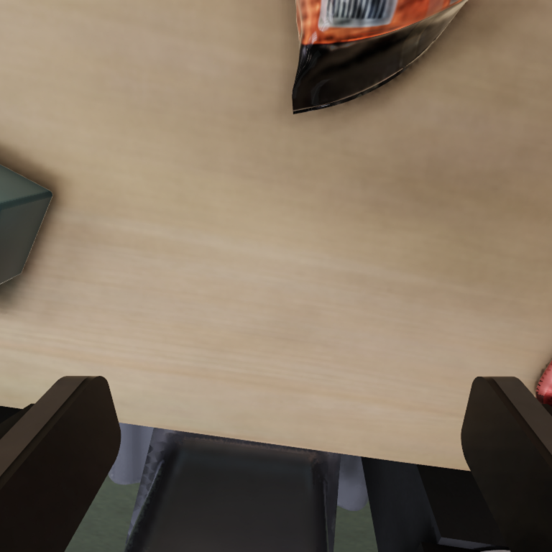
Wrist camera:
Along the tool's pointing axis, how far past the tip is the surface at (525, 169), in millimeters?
135 millimeters ahead.
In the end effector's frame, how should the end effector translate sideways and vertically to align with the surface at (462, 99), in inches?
Move the gripper 3.3 inches to the right and 2.7 inches up.
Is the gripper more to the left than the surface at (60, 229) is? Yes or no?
No.
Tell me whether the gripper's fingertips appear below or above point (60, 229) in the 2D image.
In the 2D image, the gripper's fingertips are below point (60, 229).
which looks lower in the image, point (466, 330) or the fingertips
The fingertips are lower in the image.
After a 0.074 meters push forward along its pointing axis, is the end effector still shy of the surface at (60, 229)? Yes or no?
Yes.
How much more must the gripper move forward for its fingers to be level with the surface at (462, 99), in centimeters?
About 13.5 centimeters.
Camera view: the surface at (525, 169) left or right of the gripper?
Right for the surface at (525, 169).
